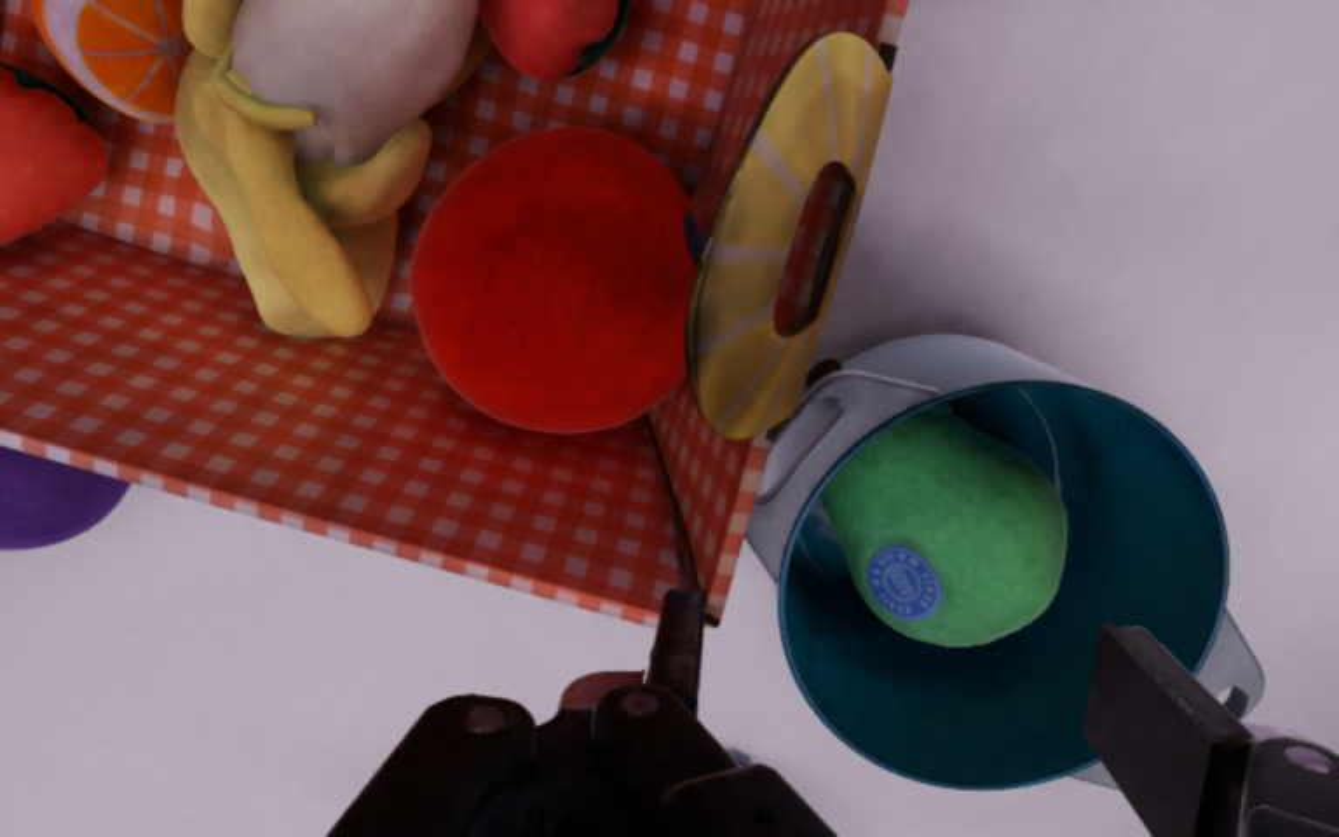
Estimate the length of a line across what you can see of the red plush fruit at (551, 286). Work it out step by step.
Actual span ≈ 7.7 cm
Edges: (533, 430), (573, 127)
Apparent span = √((573 − 533)² + (430 − 127)²) = 306 px
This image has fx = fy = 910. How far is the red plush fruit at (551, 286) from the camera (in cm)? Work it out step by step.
Distance = focal length × actual span / apparent span = 910 × 7.7 / 306 = 22.9 cm
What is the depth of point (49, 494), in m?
0.254
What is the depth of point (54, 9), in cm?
21.2
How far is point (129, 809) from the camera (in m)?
0.345
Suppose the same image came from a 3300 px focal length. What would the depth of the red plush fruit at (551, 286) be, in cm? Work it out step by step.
Distance = focal length × actual span / apparent span = 3300 × 7.7 / 306 = 83.0 cm
